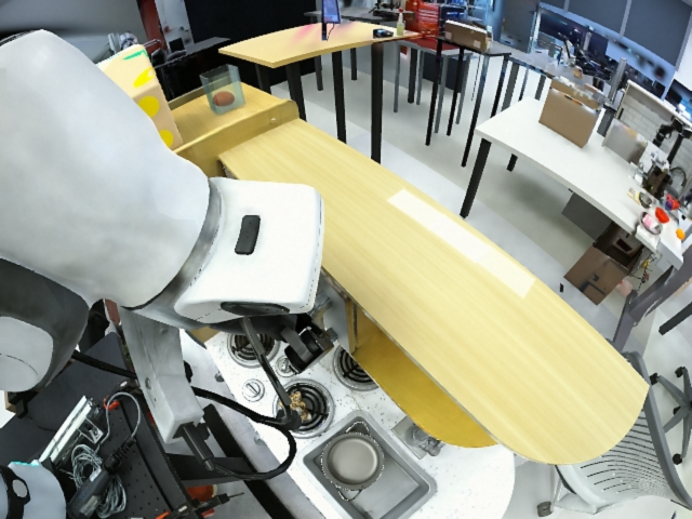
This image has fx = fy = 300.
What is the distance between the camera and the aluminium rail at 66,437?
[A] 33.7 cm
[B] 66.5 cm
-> A
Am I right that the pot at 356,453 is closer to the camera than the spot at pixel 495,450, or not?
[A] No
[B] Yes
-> A
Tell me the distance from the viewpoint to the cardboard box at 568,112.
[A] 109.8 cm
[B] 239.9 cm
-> A
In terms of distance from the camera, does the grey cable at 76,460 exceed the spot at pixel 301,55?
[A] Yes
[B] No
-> B
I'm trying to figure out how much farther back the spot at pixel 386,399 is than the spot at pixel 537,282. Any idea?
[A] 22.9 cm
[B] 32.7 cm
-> B
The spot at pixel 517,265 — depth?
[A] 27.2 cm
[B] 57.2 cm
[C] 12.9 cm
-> A
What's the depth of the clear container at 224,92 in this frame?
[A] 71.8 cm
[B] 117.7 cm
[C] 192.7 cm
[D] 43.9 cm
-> D
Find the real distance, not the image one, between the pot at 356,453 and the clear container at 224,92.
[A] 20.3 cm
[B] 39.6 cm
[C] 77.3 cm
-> C
